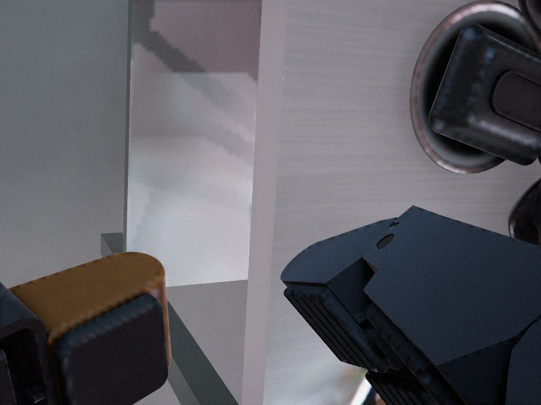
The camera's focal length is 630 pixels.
Prompt: distance the surface at 362,311 and the surface at 420,289
(in m)
Response: 0.031 m

Prompt: depth of the surface at 450,373
(in m)
Response: 0.069 m

Prompt: Compared with the surface at 420,289, is the surface at 149,364 closer to the camera? (Y/N)
Response: N

Prompt: Depth estimate for the surface at 362,311, please. (in m)
Response: 0.116 m

Prompt: How far off is the surface at 382,366 from whoever took this picture in m?
Response: 0.119 m

